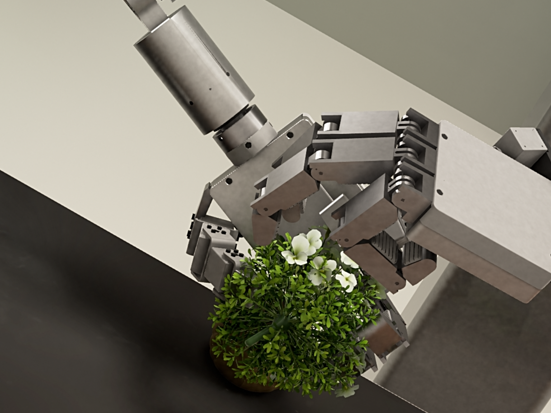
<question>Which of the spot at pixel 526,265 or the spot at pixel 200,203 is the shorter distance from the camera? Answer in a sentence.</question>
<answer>Measured from the camera, the closer of the spot at pixel 526,265 and the spot at pixel 200,203 is the spot at pixel 526,265.</answer>
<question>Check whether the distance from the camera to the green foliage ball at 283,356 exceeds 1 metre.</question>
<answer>Yes</answer>
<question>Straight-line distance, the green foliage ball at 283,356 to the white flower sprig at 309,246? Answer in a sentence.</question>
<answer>The green foliage ball at 283,356 and the white flower sprig at 309,246 are 0.08 metres apart.</answer>
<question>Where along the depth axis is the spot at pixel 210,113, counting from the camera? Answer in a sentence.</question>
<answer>The camera's distance to the spot at pixel 210,113 comes out to 1.73 metres.</answer>
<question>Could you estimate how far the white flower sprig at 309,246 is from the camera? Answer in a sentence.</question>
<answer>The distance between the lens and the white flower sprig at 309,246 is 1.67 metres.</answer>
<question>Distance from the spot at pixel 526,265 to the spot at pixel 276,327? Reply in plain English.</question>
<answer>Straight-line distance, the spot at pixel 276,327 to the spot at pixel 526,265: 0.22 metres.</answer>
